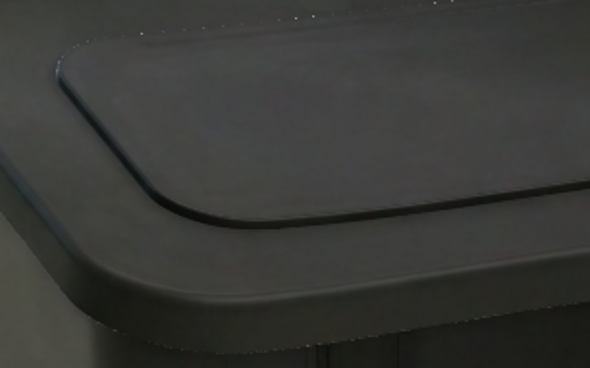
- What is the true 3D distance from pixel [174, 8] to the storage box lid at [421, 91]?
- approximately 0.5 feet
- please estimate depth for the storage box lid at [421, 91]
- approximately 7.5 feet
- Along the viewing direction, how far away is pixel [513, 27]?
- approximately 7.7 feet
